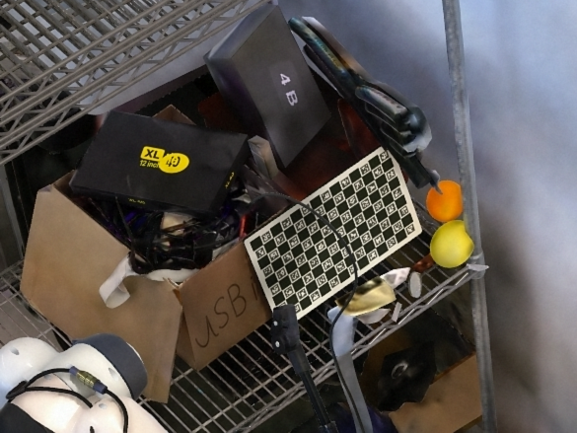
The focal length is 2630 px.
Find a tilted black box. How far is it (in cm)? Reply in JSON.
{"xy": [245, 77], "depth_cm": 424.2}
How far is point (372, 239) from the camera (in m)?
4.264
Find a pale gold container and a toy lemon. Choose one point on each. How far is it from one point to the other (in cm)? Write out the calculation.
Pale gold container: at (367, 306), depth ≈ 424.1 cm
Toy lemon: at (454, 247), depth ≈ 427.4 cm
Offset in the image plane ≈ 17.0 cm
Depth offset = 427.4 - 424.1 = 3.3 cm
Straight-line distance = sqrt(offset in the image plane^2 + depth offset^2) = sqrt(17.0^2 + 3.3^2) = 17.3 cm
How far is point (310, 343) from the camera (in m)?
4.406
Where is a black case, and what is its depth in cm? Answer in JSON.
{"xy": [169, 169], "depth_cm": 416.9}
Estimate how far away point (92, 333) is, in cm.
425.1
